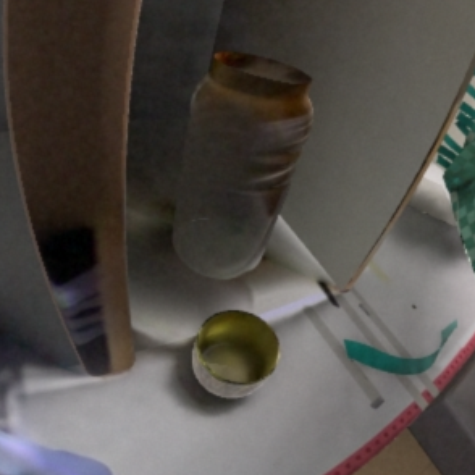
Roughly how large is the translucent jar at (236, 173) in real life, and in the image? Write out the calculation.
True span ≈ 17.8 cm
Endpoints: (210, 277), (265, 58)
Span in pixels = √((265 - 210)² + (277 - 58)²) = 226 px
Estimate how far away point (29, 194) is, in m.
0.078
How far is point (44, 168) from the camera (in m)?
0.075
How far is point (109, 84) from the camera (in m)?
0.072
